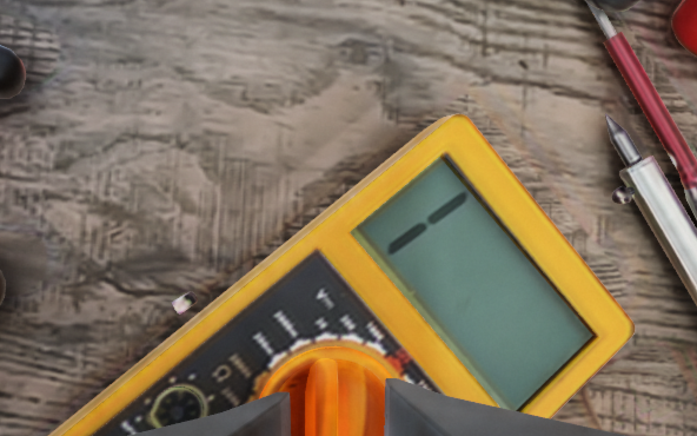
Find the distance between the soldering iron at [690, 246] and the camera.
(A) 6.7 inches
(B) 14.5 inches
A
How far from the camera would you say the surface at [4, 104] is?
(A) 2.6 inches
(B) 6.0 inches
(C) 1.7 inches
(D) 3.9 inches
B
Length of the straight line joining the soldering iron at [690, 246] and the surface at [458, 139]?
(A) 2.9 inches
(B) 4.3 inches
A
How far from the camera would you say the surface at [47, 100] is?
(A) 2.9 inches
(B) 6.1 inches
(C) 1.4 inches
B
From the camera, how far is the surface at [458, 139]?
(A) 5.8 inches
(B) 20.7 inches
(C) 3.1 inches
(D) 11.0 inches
A
